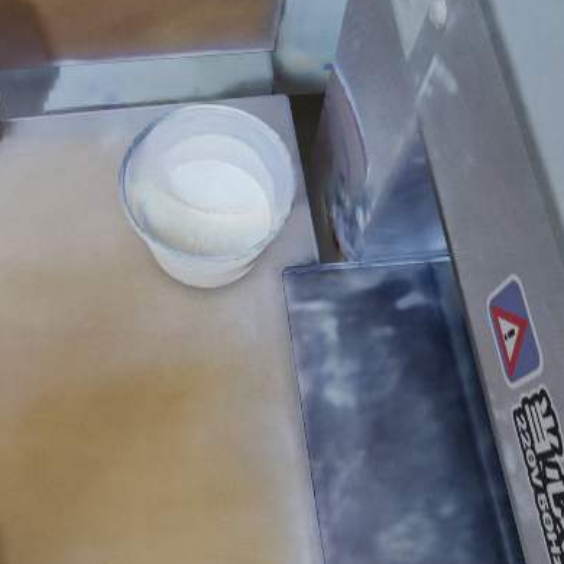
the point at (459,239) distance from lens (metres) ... 0.336
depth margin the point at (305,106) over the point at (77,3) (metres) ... 0.202
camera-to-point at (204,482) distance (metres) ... 0.485
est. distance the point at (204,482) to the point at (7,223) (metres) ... 0.225
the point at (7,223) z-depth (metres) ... 0.528
